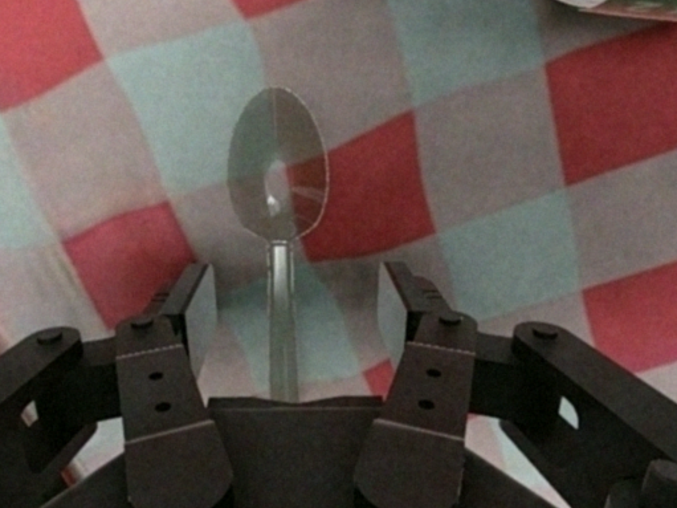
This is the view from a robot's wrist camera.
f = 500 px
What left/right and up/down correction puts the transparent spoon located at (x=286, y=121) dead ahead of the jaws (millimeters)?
3mm to the left; 51mm up.

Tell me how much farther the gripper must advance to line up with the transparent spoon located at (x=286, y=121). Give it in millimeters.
About 13mm.

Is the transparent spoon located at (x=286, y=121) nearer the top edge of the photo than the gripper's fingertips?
Yes.

